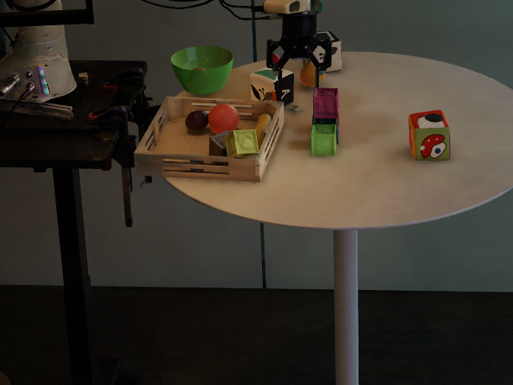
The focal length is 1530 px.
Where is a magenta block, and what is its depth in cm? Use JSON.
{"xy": [326, 101], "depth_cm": 345.0}
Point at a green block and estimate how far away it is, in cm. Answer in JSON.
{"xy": [319, 137], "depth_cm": 340.3}
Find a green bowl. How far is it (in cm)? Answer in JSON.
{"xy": [183, 71], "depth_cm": 366.9}
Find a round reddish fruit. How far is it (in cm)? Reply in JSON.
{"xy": [220, 114], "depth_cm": 347.9}
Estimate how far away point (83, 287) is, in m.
3.97
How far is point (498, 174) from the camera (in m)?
3.32
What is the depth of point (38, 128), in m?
3.64
